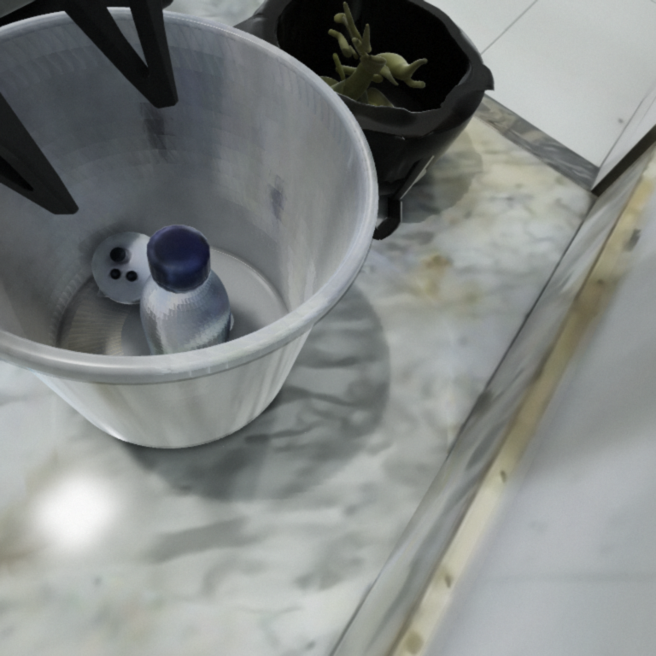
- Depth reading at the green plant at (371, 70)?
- Approximately 534 mm.
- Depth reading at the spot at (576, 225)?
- Approximately 668 mm.
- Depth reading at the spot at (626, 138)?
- Approximately 732 mm.
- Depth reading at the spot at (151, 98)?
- Approximately 236 mm.
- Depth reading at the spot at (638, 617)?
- Approximately 186 mm.
